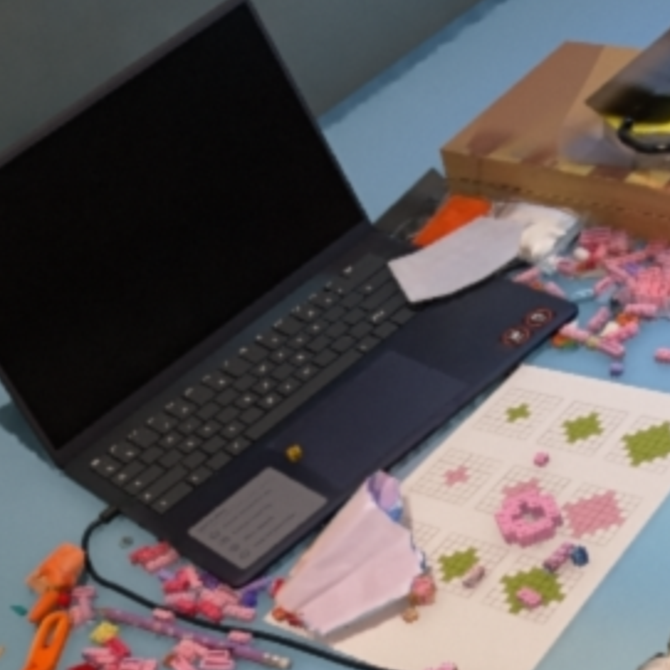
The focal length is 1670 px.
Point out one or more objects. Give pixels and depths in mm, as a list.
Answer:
- dark laptop (169,379): 1304 mm
- wooden box (537,164): 1316 mm

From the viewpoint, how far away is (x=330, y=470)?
1161 mm

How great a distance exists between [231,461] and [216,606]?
0.474 ft

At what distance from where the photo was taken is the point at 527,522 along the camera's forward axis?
3.518 feet

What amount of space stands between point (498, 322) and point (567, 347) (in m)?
0.062

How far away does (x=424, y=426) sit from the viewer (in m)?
1.170

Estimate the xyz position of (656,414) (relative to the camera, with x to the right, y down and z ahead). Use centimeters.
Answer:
(21.2, 5.3, 112.0)

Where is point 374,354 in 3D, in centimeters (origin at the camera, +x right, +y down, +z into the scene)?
(2.9, 1.5, 125.5)

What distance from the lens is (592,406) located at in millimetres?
1146

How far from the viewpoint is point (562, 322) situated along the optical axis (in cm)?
121.9

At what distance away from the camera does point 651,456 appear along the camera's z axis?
1.089 m

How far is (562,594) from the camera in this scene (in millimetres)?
1013

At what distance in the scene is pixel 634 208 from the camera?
126.8 centimetres
